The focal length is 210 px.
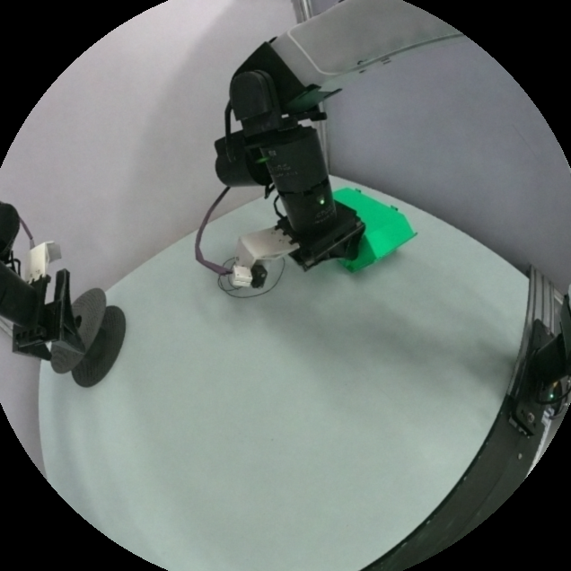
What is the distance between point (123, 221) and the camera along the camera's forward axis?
39.7 centimetres

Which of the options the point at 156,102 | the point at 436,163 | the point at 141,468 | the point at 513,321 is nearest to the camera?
the point at 141,468

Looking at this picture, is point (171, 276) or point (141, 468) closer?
point (141, 468)

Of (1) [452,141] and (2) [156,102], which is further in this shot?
(1) [452,141]

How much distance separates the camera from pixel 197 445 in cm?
19.2

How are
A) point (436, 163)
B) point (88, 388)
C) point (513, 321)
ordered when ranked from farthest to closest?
point (436, 163)
point (88, 388)
point (513, 321)

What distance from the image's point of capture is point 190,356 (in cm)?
27.8

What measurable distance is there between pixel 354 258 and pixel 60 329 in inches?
16.40

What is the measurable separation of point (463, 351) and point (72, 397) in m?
0.69

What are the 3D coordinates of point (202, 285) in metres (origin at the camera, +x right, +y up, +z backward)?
(-0.153, 0.001, -0.372)

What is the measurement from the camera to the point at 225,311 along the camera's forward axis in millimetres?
324

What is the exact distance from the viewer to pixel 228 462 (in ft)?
0.58

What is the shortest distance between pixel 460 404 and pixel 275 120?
0.36 meters

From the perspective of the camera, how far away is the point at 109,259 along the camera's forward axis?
0.42m

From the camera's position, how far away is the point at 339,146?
2.012 ft

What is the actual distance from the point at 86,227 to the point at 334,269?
567 mm

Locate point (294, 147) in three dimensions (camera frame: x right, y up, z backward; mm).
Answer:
(7, 115, -152)

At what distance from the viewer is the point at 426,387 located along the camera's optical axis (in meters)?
0.20

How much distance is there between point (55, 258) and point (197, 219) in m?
0.39

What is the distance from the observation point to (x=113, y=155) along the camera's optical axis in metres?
0.30

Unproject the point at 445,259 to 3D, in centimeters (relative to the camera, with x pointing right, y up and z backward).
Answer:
(30.9, 4.9, -32.7)

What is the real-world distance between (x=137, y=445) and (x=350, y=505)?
282mm
